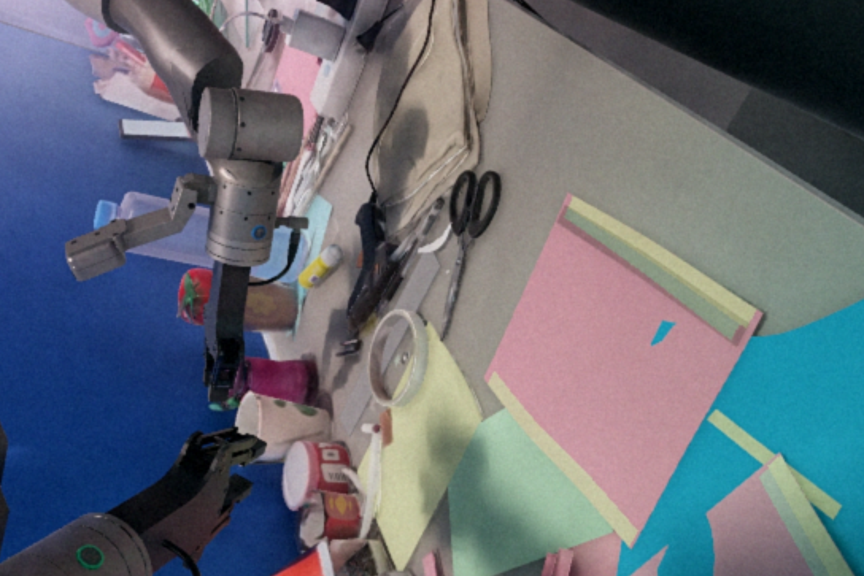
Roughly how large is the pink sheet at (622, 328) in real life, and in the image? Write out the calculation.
Actual span ≈ 15.5 cm
Opposite edges: (550, 458), (667, 250)
Span in the image = √((667 - 550)² + (458 - 250)²) = 239 px
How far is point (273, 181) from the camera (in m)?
0.681
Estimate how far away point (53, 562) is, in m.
0.380
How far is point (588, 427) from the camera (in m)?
0.501
